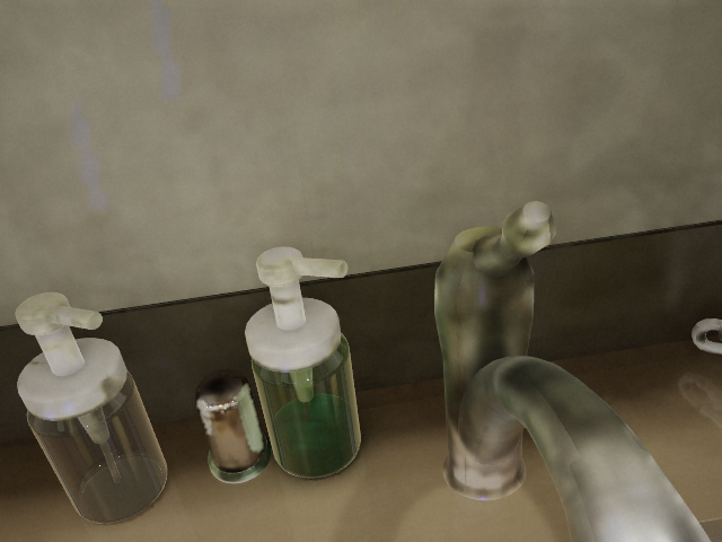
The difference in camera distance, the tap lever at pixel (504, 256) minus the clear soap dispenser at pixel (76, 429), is -0.077 m.
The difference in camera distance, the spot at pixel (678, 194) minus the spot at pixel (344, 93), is 0.069 m.
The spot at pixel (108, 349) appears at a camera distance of 0.380 m.
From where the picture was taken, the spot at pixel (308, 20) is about 0.343 m away.
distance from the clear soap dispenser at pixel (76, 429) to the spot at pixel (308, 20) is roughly 0.266 m
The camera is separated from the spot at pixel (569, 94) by 0.386 m.
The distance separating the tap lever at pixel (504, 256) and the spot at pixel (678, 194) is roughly 0.226 m.
